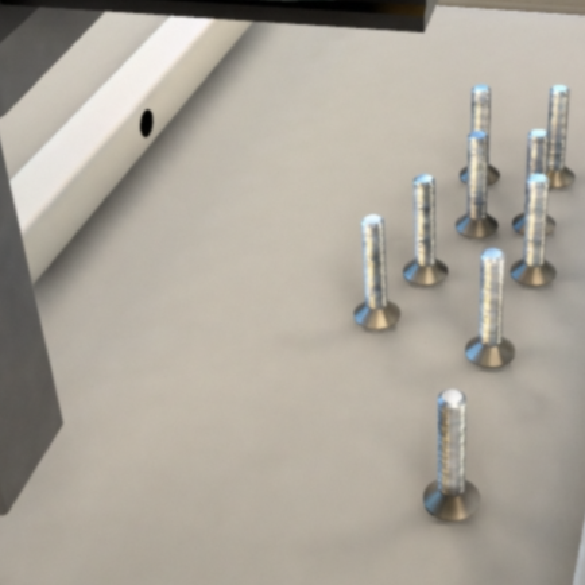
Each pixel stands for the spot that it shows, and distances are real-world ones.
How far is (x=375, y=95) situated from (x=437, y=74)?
0.02m

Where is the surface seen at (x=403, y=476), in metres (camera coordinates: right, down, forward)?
(0.021, 0.034, 0.213)

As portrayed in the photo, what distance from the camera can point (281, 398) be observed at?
23.2cm

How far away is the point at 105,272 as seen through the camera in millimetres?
271

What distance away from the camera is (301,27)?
37.1 cm

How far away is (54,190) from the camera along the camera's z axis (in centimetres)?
27.2

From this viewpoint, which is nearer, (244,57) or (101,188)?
(101,188)

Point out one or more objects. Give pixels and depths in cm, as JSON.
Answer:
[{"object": "small silver screw", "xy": [446, 489], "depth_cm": 20.2}]

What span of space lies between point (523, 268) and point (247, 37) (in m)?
0.15

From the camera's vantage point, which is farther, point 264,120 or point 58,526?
point 264,120

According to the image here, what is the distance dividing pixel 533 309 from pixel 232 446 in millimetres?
74

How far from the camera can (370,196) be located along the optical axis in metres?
0.29

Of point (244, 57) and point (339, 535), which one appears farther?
point (244, 57)

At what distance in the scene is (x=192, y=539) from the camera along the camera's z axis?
0.20 meters

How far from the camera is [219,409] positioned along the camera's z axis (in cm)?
23.1

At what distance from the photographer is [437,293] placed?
10.03 inches

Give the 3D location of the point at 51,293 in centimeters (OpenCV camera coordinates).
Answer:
(-5.6, 0.0, 26.6)

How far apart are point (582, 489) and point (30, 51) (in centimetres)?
14.2
